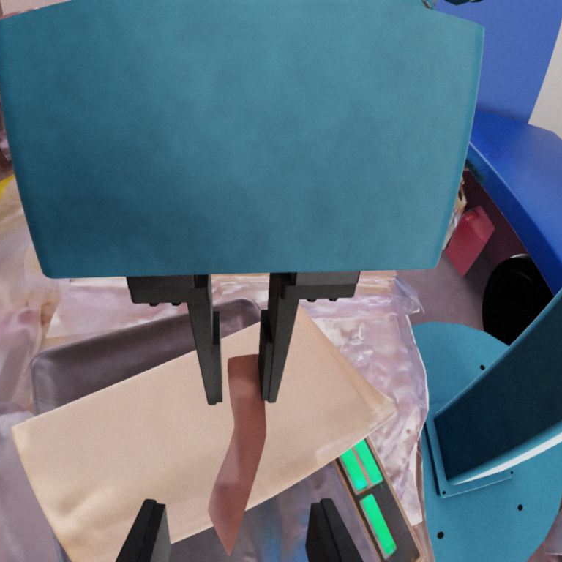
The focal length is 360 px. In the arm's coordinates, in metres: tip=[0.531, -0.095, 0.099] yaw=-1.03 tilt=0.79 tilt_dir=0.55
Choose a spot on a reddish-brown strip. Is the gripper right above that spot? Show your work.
Reddish-brown strip: at (253, 432)
Spot straight below the gripper: (238, 530)
Error right in the image ≈ 0.008 m
Error up in the image ≈ 0.046 m
Image right, in the arm's axes = (cos(yaw), sin(yaw)) = (cos(-1.03), sin(-1.03)) = (0.515, -0.857)
Image up, in the arm's axes = (-sin(yaw), cos(yaw)) = (0.857, 0.515)
Move = error right × image right + error up × image up = 0.008 × (0.515, -0.857) + 0.046 × (0.857, 0.515) = (0.044, 0.017) m
New position = tip + move = (0.531, -0.095) + (0.044, 0.017) = (0.575, -0.078) m
Length of the move = √(0.044² + 0.017²) = 0.047 m
Lined up (within 0.02 m)? 0.047 ≥ 0.02, so no
